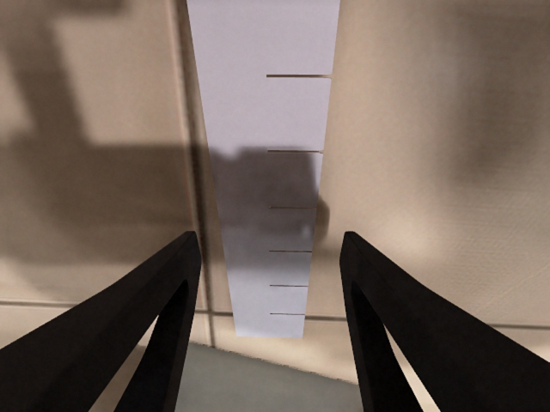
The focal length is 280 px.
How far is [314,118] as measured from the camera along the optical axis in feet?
0.25

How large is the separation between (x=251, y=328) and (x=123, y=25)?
12.7cm

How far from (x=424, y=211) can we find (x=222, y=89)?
0.08 metres

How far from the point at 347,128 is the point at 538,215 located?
0.08m

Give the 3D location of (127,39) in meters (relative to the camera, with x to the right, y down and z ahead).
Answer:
(-0.036, -0.040, 0.068)

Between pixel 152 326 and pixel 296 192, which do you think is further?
pixel 152 326

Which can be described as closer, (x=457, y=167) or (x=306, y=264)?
(x=457, y=167)

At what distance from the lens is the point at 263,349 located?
0.512ft

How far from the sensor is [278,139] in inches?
3.14

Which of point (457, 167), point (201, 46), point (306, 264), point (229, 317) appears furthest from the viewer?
point (229, 317)

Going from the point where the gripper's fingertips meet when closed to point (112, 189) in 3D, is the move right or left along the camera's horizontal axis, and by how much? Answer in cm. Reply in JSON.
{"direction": "left", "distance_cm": 5.3}

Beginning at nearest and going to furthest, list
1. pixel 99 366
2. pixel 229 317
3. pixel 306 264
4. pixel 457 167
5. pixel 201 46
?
pixel 99 366, pixel 201 46, pixel 457 167, pixel 306 264, pixel 229 317

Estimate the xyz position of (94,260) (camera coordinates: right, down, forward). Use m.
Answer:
(-0.073, 0.022, 0.113)

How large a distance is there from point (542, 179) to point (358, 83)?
0.236 feet

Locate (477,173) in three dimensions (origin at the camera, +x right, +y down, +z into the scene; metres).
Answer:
(0.065, -0.010, 0.091)

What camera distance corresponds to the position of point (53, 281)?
12.1 centimetres

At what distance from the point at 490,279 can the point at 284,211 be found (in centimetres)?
9.9

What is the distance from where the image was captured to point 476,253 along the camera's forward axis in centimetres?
11.2

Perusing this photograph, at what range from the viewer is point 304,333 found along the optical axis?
146 millimetres

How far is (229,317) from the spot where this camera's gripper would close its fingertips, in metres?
0.07

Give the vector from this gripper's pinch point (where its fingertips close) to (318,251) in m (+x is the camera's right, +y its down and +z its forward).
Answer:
(0.019, 0.005, 0.019)

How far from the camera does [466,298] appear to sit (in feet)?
0.42

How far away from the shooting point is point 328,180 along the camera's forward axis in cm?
9.2

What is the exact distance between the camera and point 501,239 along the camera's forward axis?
4.24 inches

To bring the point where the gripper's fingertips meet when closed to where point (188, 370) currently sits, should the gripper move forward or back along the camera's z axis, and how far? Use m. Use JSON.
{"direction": "forward", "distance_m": 0.047}

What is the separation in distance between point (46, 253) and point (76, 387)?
0.318 feet

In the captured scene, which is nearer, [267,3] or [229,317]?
[267,3]
